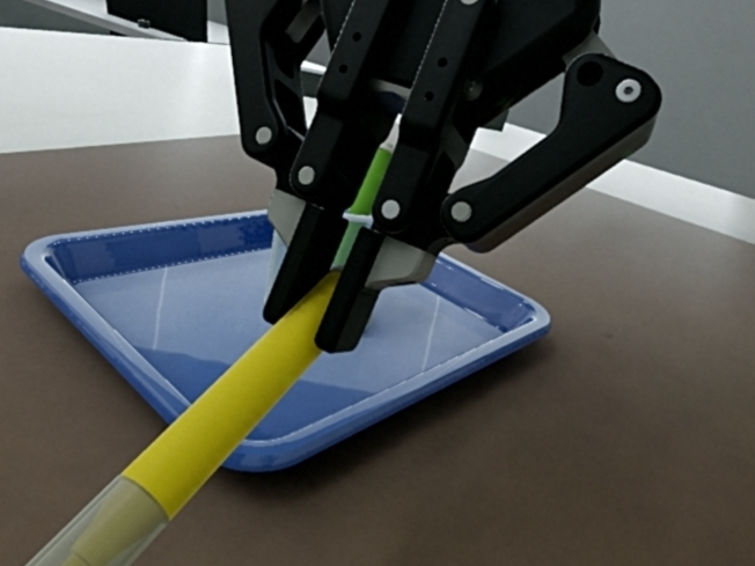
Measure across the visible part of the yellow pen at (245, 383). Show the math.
True span ~ 1.5 cm
Endpoints: (230, 368), (270, 408)
Span in pixels = sqrt((270 - 230)**2 + (408 - 368)**2) = 57 px
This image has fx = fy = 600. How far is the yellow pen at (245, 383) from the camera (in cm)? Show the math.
Depth = focal length * true span / span in pixels = 600 * 1.5 / 57 = 15.8 cm
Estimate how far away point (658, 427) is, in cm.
42.2
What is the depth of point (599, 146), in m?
0.145
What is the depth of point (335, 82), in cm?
16.5
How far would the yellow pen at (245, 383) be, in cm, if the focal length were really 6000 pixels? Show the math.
Depth = focal length * true span / span in pixels = 6000 * 1.5 / 57 = 157.9 cm
